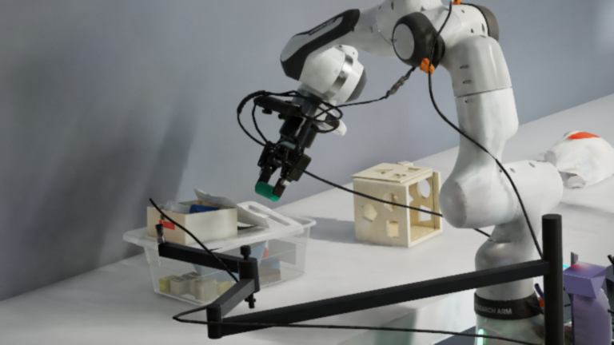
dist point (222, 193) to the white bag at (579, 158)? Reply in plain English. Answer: approx 87 cm
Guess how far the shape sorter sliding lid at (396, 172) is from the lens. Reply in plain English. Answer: Approximately 452 cm.
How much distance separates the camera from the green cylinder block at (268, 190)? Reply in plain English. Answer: About 428 cm from the camera.
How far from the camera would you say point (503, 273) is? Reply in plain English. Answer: Roughly 341 cm from the viewpoint.
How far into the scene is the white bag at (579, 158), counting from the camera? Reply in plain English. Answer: It's about 487 cm away.
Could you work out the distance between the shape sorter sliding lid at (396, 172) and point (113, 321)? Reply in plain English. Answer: My estimate is 80 cm.
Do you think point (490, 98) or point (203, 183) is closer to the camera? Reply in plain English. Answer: Pretty sure it's point (490, 98).
